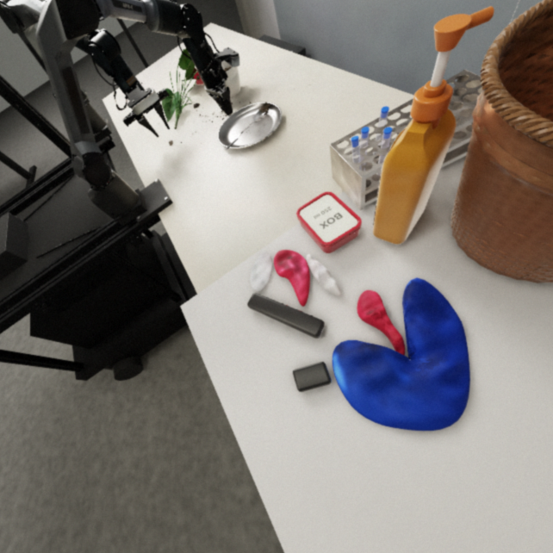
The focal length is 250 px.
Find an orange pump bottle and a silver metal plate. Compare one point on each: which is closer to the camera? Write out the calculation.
Orange pump bottle: pixel (429, 105), depth ≈ 26.6 cm
Silver metal plate: pixel (241, 117), depth ≈ 79.6 cm
Comparison: 26.6 < 79.6
Closer to the camera: orange pump bottle
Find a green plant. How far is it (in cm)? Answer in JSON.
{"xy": [173, 100], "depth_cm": 92.8}
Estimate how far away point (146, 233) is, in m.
1.427
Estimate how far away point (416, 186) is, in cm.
32.1
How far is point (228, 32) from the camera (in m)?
1.162
